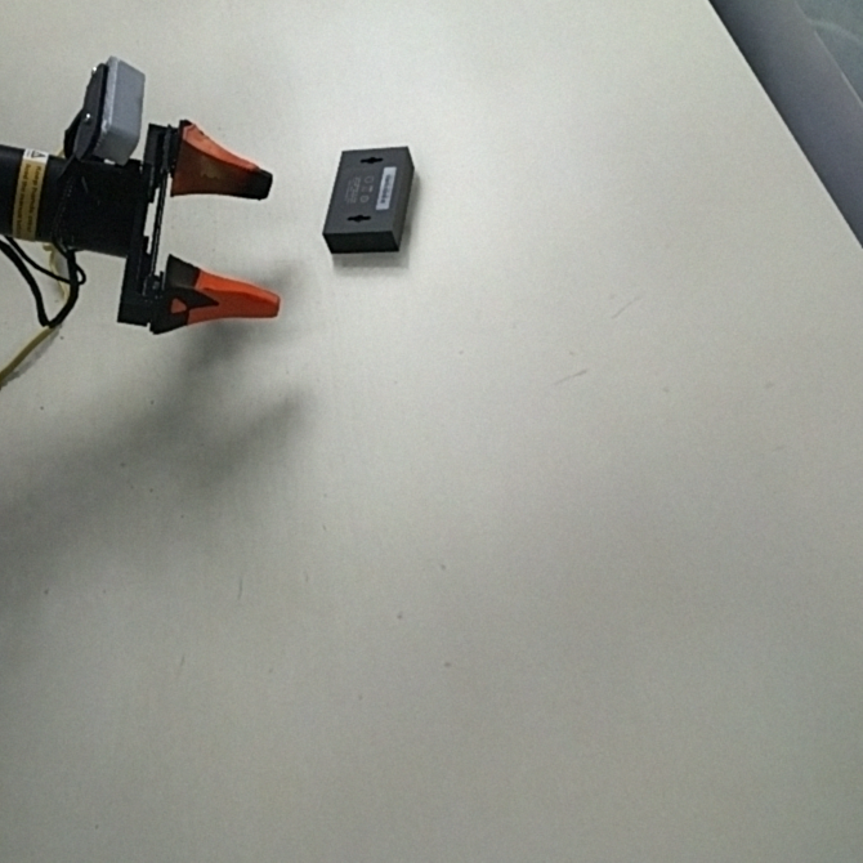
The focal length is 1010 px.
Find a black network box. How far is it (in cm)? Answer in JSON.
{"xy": [383, 199], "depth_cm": 72.1}
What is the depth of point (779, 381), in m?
0.589
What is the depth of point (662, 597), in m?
0.537
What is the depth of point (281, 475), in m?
0.641
